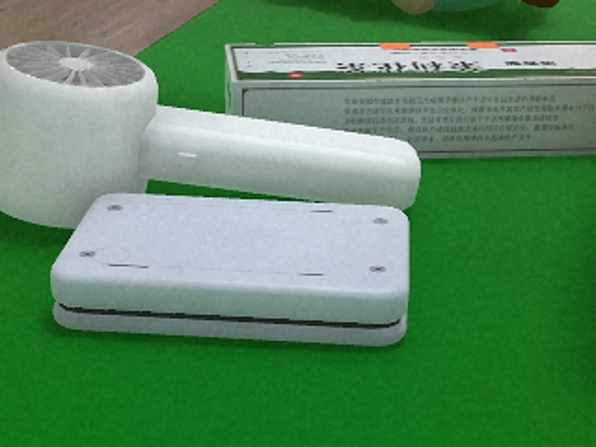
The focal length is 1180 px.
(1) What distance separates the white handheld fan @ column 97, row 108 from the camera? Reply in plain English.
Solution: About 394 mm from the camera.
(2) What distance separates pixel column 86, row 88 from the camera? Reply in plain English.
Solution: About 393 mm from the camera.
(3) What distance separates pixel column 308, row 95 from the camera? Reply in plain English.
Solution: About 478 mm from the camera.
(4) What distance separates pixel column 568, row 88 from the camera? Reply in plain English.
Solution: About 488 mm from the camera.
